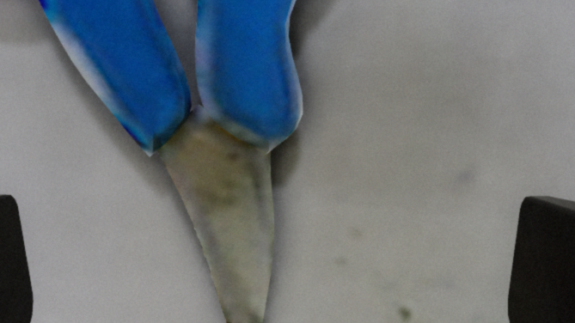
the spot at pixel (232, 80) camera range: 114 millimetres
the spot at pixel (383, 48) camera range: 119 millimetres
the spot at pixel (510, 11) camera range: 116 millimetres
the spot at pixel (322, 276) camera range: 137 millimetres
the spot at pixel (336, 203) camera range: 131 millimetres
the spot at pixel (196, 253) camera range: 137 millimetres
